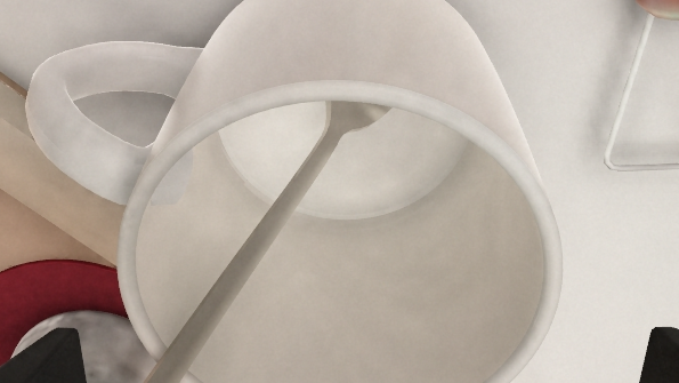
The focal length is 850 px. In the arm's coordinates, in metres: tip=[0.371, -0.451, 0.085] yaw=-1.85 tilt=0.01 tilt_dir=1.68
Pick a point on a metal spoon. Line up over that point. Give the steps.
Metal spoon: at (225, 290)
Spot straight below the gripper: (357, 15)
Gap right in the image ≈ -0.029 m
Gap up in the image ≈ -0.042 m
Image right, in the arm's axes = (cos(yaw), sin(yaw)) = (cos(-1.85), sin(-1.85)) = (-0.276, -0.961)
Image up, in the arm's axes = (-sin(yaw), cos(yaw)) = (0.961, -0.276)
Move = gap right * image right + gap up * image up = -0.029 * (-0.276, -0.961) + (-0.042) * (0.961, -0.276) = (-0.032, 0.039) m
New position = tip + move = (0.371, -0.451) + (-0.032, 0.039) = (0.339, -0.412) m
Length of the move = sqrt((-0.032)^2 + 0.039^2) = 0.050 m
Lined up before the move (within 0.02 m)? 0.050 >= 0.02, so no
